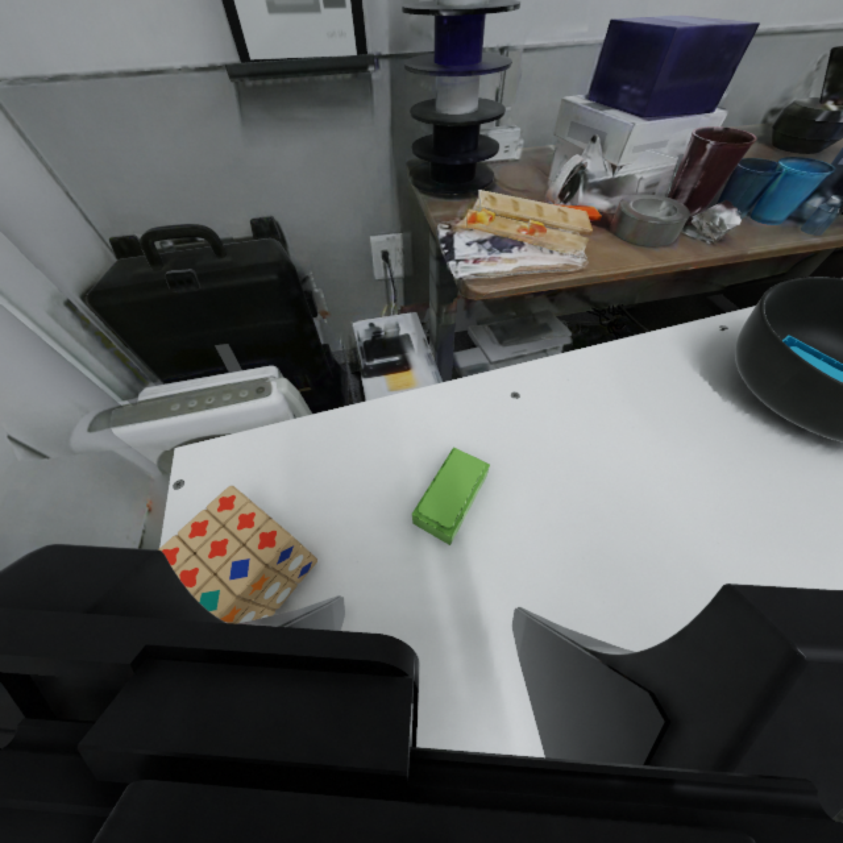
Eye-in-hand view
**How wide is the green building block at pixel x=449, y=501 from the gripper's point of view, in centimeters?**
3.3 centimeters

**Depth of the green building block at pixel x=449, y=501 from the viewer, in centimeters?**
23.2 centimeters

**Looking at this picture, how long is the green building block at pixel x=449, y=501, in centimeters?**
6.5 centimeters

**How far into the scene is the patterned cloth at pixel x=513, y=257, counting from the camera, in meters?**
0.564 meters

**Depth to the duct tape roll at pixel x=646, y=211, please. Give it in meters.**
0.646 meters

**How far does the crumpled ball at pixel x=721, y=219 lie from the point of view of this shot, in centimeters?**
58.4 centimeters

